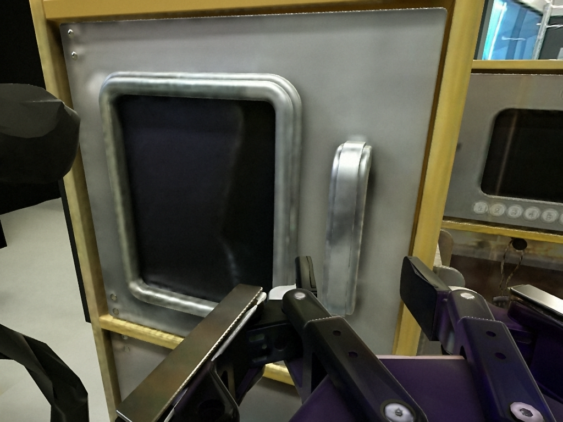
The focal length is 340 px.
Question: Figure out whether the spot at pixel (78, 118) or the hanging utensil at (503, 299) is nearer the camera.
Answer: spot at pixel (78, 118)

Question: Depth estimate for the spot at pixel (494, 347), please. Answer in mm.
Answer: 87

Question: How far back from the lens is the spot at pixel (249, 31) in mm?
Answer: 194

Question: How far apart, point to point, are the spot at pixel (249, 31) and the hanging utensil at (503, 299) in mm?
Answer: 527

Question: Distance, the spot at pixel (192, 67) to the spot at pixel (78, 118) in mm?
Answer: 167

